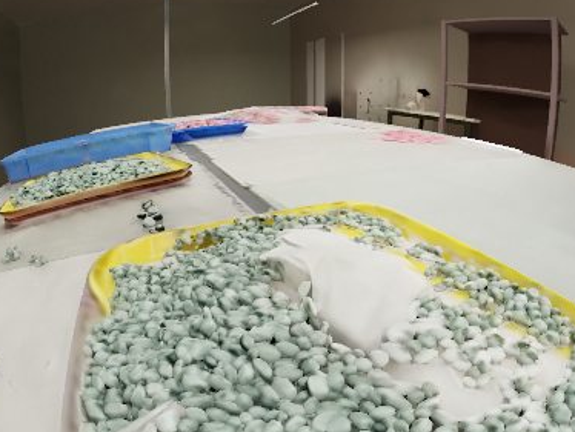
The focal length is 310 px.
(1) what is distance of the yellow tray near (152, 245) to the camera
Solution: 18.9 centimetres
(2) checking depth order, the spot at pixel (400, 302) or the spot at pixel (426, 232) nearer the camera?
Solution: The spot at pixel (400, 302)
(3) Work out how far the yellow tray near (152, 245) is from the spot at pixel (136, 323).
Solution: 7.5 centimetres
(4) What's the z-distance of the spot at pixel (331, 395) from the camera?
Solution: 8.4 centimetres
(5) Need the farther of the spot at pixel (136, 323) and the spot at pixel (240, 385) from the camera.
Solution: The spot at pixel (136, 323)
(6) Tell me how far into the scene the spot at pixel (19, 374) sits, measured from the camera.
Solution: 8.8 centimetres
